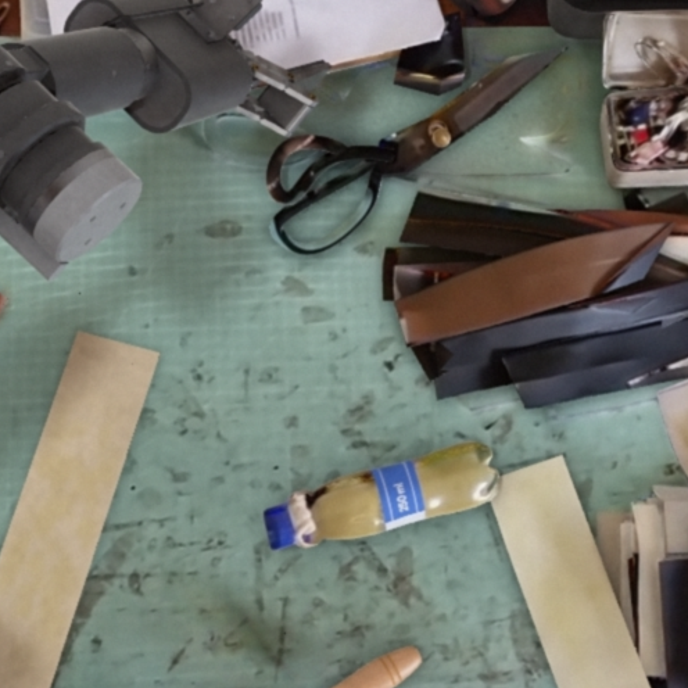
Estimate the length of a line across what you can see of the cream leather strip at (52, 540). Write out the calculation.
Real size ≈ 6.5 cm
Edges: (9, 526), (94, 554)
Apparent size = √((94 − 9)² + (554 − 526)²) = 89 px
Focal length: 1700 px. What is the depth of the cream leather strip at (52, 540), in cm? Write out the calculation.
Depth = focal length × real size / apparent size = 1700 × 6.5 / 89 = 124.2 cm
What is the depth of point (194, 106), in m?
0.978
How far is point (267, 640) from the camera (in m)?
1.255
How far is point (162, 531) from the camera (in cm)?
126.9
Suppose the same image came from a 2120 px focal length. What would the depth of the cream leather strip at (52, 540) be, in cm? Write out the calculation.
Depth = focal length × real size / apparent size = 2120 × 6.5 / 89 = 154.8 cm
